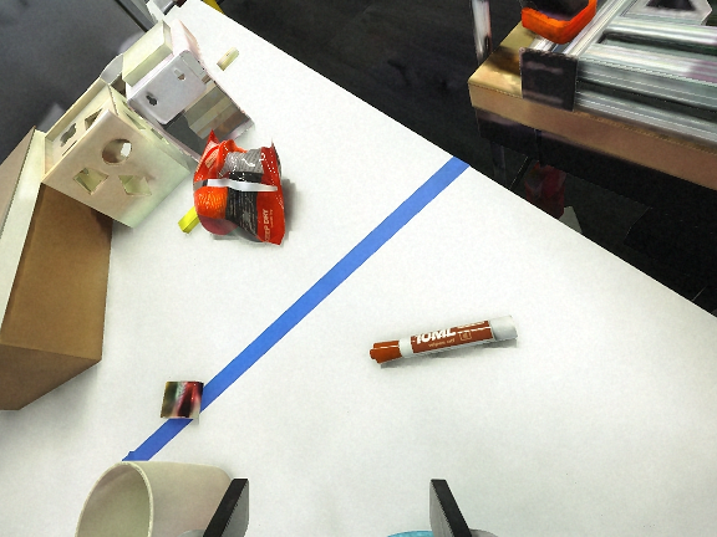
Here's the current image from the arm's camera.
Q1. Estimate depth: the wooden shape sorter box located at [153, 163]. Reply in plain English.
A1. Around 20.7 in.

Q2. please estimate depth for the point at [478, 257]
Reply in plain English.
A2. 12.4 in or so.

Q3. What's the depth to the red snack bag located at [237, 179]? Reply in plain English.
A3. Maybe 15.5 in.

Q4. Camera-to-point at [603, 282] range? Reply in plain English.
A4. That's 10.6 in.

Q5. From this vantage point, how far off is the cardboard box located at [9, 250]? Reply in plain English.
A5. Depth: 17.1 in.

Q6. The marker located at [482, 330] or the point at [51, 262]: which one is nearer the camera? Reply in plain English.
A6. The nearer one is the marker located at [482, 330].

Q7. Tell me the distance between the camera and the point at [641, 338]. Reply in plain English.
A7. Estimated at 9.7 in.

